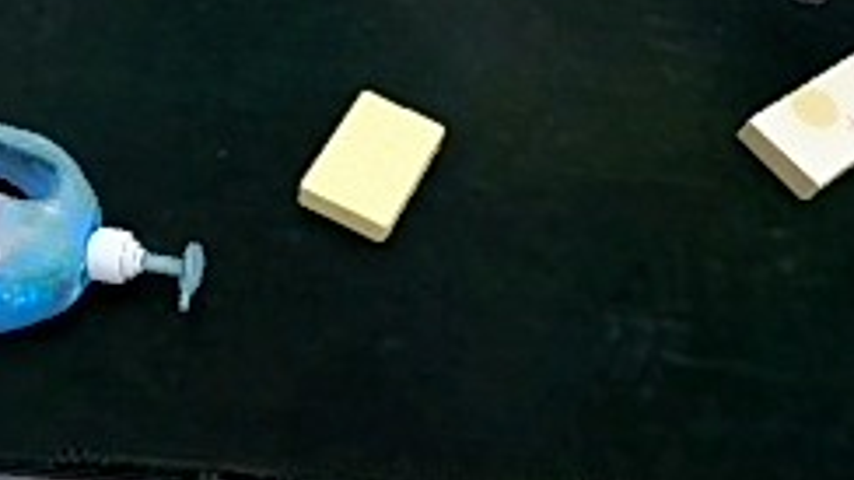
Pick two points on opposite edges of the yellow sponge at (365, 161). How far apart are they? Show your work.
Physical span ~ 6.9 cm
Edges: (329, 141), (412, 189)
Span in pixels = sqrt((412 - 329)**2 + (189 - 141)**2) = 96 px
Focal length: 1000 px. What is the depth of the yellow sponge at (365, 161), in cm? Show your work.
Depth = focal length * physical span / span in pixels = 1000 * 6.9 / 96 = 71.9 cm
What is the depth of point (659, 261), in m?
0.73
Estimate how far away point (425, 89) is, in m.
0.78
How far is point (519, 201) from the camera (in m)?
0.74
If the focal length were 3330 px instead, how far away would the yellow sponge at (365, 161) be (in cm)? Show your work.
Depth = focal length * physical span / span in pixels = 3330 * 6.9 / 96 = 239.3 cm
